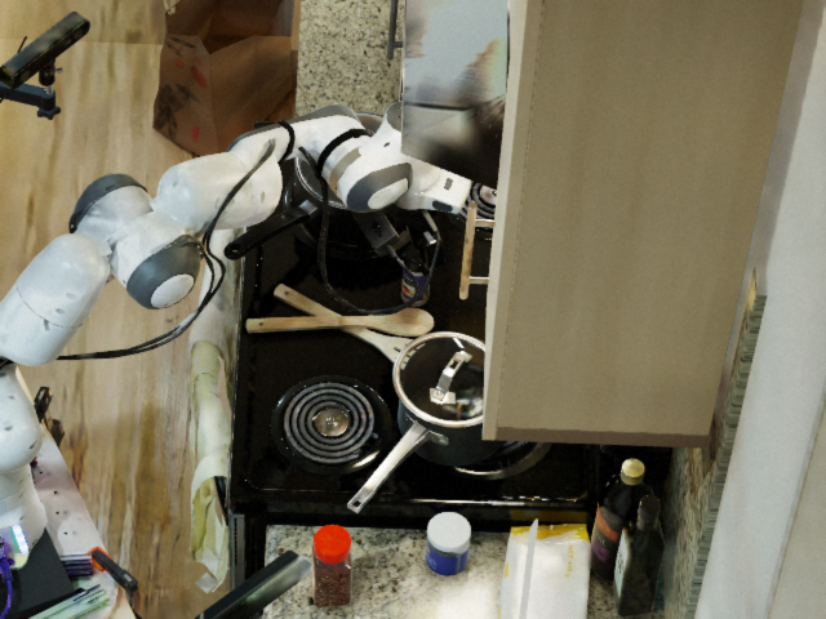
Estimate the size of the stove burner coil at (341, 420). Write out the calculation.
True size ≈ 13.9 cm
Endpoints: (286, 434), (372, 413)
Size in the image = √((372 − 286)² + (434 − 413)²) = 89 px
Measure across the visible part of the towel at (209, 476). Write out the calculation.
True size ≈ 42.5 cm
Endpoints: (209, 342), (209, 593)
Size in the image = 593 − 342 = 251 px
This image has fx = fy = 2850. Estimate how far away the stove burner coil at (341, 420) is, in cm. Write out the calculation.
Distance = focal length × true size / size in the image = 2850 × 13.9 / 89 = 445.1 cm
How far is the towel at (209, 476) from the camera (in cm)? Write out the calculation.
Distance = focal length × true size / size in the image = 2850 × 42.5 / 251 = 482.6 cm
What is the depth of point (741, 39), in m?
3.145
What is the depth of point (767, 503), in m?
3.399
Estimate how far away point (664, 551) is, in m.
4.165
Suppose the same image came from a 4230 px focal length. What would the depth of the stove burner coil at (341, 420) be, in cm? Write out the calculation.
Distance = focal length × true size / size in the image = 4230 × 13.9 / 89 = 660.6 cm
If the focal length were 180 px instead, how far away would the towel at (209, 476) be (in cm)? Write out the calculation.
Distance = focal length × true size / size in the image = 180 × 42.5 / 251 = 30.5 cm
